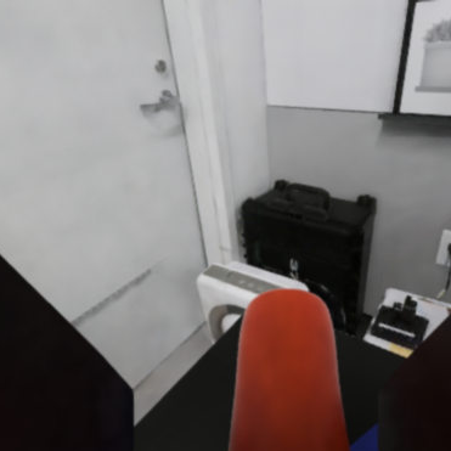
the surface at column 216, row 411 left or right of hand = left
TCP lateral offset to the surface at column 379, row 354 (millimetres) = right 93
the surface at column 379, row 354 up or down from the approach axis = down
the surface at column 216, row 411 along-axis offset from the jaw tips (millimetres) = 169
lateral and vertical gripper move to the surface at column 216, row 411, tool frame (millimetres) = left 27, then down 92
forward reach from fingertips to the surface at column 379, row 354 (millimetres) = 200
